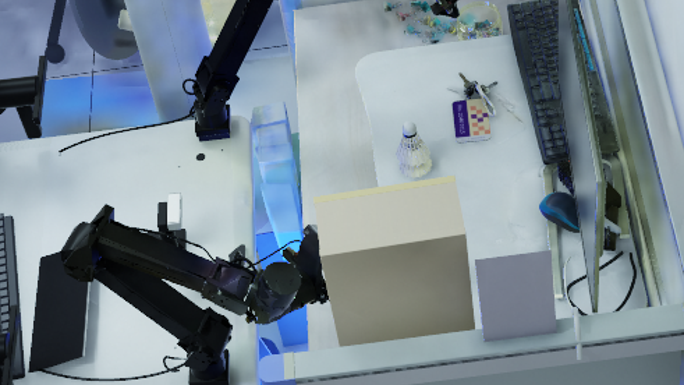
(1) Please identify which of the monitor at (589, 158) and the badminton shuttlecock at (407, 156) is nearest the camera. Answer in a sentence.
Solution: Of the monitor at (589, 158) and the badminton shuttlecock at (407, 156), the shallower in depth is the monitor.
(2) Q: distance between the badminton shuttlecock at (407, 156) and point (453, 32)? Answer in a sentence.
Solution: Point (453, 32) lies at a distance from the badminton shuttlecock at (407, 156) of about 1.5 feet.
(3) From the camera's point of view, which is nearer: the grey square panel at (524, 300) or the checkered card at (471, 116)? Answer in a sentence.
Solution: In this photo, of the grey square panel at (524, 300) and the checkered card at (471, 116), the one closer to the camera is the grey square panel.
